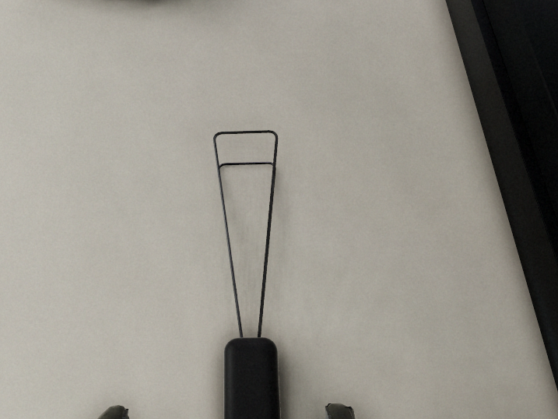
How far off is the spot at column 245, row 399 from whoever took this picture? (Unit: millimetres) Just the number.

104

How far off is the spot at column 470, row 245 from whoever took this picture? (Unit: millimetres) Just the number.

136

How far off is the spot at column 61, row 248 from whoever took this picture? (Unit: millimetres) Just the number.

130

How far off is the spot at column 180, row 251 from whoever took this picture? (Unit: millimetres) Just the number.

131

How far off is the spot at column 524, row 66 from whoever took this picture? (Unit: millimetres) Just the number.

140

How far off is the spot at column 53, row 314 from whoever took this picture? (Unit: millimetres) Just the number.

121

